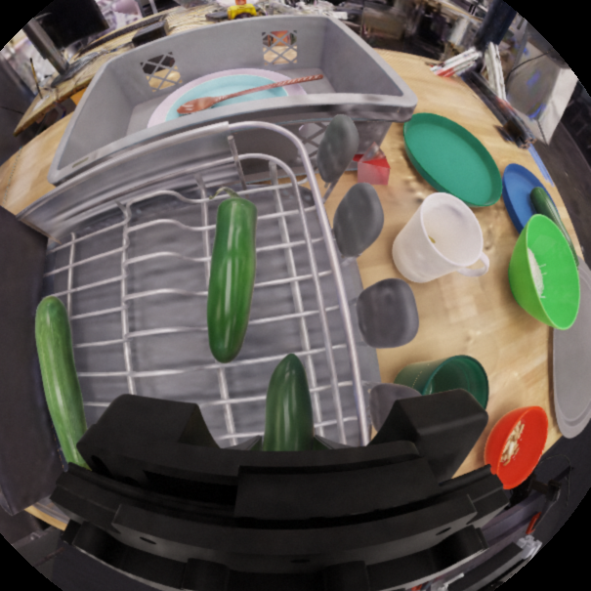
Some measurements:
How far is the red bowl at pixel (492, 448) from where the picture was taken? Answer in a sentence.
The red bowl at pixel (492, 448) sits 17.8 cm from the camera.
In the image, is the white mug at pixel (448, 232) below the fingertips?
No.
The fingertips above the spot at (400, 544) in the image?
Yes.
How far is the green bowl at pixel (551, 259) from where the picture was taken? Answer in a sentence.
The green bowl at pixel (551, 259) sits 22.4 cm from the camera.
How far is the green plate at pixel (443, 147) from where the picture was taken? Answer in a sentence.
The green plate at pixel (443, 147) sits 29.7 cm from the camera.
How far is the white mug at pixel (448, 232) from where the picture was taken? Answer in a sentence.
The white mug at pixel (448, 232) sits 22.6 cm from the camera.
